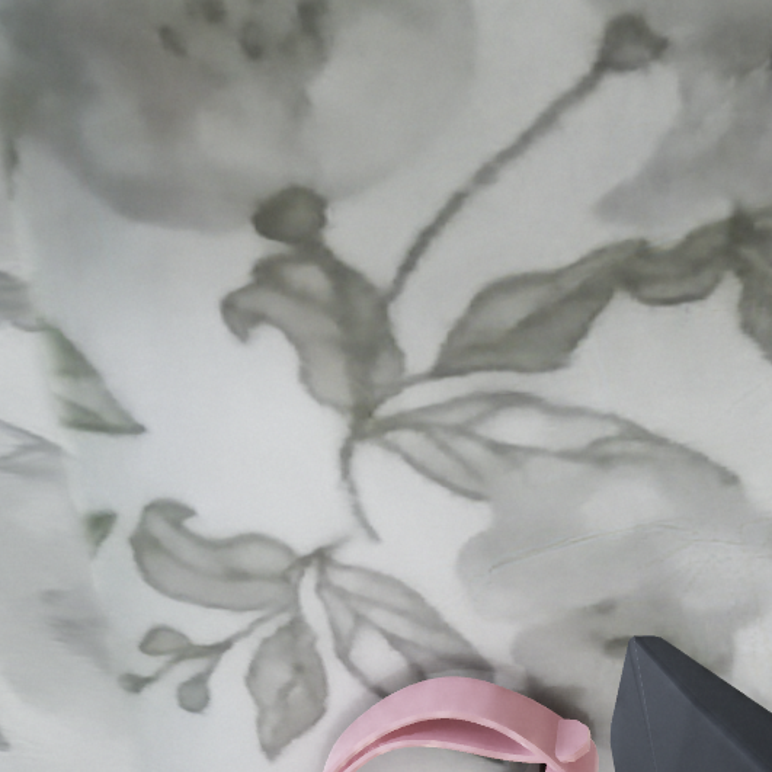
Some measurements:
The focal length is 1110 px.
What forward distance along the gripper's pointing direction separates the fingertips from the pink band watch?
Along where the gripper points, the separation between its tips and the pink band watch is 0.072 metres.
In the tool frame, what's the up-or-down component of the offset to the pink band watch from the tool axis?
On the wrist cam picture, the pink band watch is away from where the fingers aim, vertically, by 0.073 metres down.
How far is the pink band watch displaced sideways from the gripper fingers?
The sideways correction needed to align the end effector with the pink band watch is 0.029 metres to the right.
